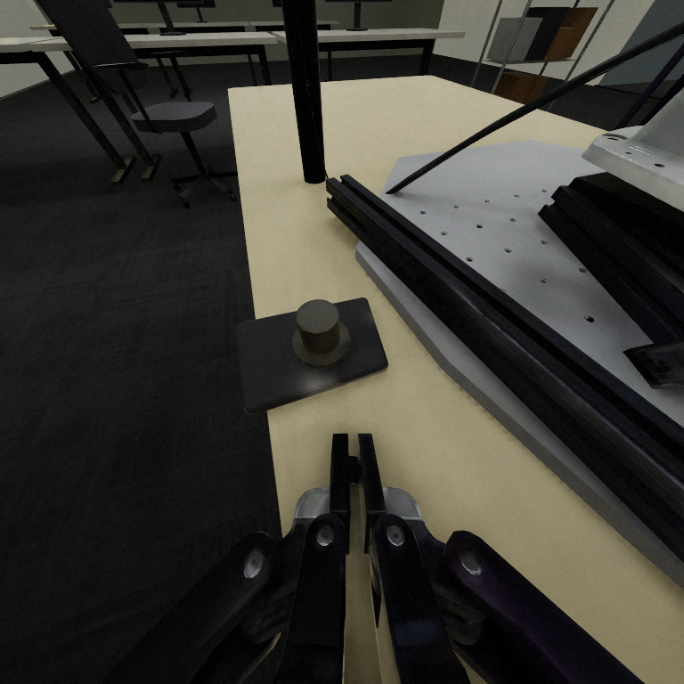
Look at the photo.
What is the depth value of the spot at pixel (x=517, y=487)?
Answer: 10.1 cm.
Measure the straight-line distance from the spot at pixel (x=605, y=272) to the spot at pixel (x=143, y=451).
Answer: 118.9 cm.
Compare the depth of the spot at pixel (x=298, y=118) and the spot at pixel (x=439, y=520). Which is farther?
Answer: The spot at pixel (x=298, y=118).
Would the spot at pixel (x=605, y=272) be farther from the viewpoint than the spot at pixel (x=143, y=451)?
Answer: No.
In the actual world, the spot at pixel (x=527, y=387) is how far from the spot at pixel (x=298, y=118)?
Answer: 33.3 cm.
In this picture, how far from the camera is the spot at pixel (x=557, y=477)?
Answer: 10.3 cm.
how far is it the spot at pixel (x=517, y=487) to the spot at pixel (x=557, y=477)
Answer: 2.3 cm.
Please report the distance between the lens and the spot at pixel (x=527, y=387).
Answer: 10.6 cm.
